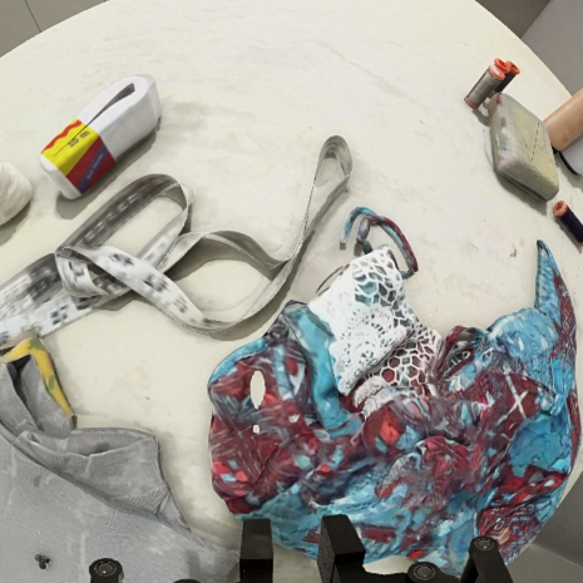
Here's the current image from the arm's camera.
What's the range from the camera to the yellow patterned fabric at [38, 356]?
15.5 cm
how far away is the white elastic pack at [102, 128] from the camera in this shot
17.0 cm
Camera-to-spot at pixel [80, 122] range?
16.8 cm
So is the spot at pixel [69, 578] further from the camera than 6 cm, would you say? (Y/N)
Y
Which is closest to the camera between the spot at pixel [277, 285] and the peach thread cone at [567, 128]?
the spot at pixel [277, 285]
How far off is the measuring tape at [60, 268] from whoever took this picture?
16.1 cm
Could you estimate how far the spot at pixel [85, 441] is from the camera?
14.2 cm
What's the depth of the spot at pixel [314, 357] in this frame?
17.5 cm
